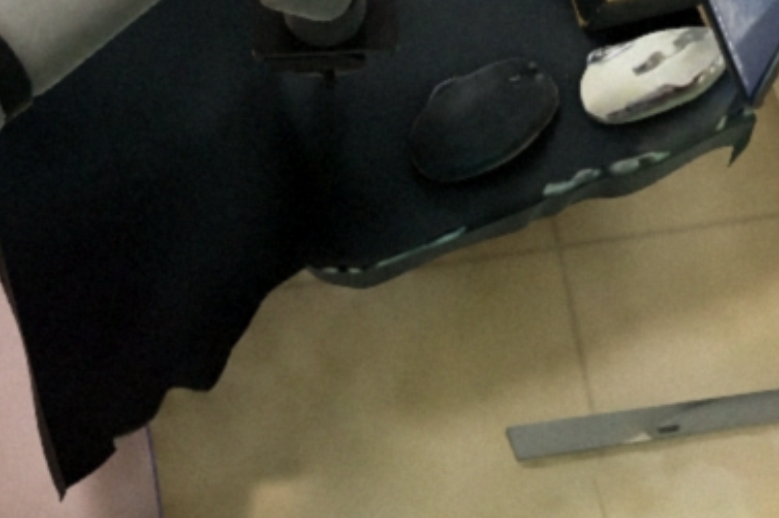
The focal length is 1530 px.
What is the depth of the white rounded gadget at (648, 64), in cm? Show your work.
Real size ≈ 6.0 cm
Edges: (641, 37), (661, 111)
Size in pixels = √((661 − 641)² + (111 − 37)²) = 77 px
Distance = focal length × real size ÷ size in pixels = 1530 × 6.0 ÷ 77 = 119.2 cm
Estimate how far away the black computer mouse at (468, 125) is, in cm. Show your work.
Real size ≈ 12.4 cm
Edges: (409, 147), (557, 92)
Size in pixels = √((557 − 409)² + (147 − 92)²) = 158 px
Distance = focal length × real size ÷ size in pixels = 1530 × 12.4 ÷ 158 = 120.1 cm
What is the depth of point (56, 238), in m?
1.173
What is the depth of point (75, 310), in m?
1.150
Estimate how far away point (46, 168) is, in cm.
119.8
